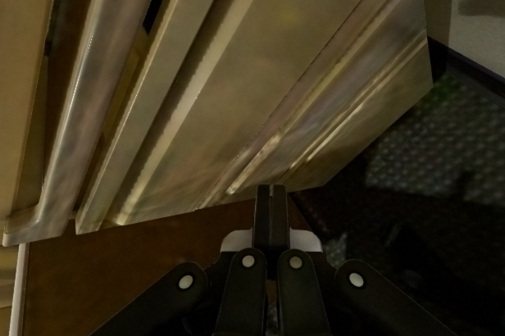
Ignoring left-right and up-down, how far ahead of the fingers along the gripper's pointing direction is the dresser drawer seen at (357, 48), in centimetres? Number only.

16.8

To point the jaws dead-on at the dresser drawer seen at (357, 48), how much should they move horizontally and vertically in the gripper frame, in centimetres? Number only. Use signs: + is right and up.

[9.7, 6.7]

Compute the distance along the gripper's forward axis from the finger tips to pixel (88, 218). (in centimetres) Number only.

6.1

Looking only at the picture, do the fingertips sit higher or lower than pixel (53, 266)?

higher

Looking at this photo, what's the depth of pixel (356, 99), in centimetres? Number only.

33.3

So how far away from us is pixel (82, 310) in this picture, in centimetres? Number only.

24.9

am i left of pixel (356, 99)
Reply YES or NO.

YES

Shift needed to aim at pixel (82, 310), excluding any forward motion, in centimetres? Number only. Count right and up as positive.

[-22.2, -21.1]

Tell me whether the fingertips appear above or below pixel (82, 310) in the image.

above

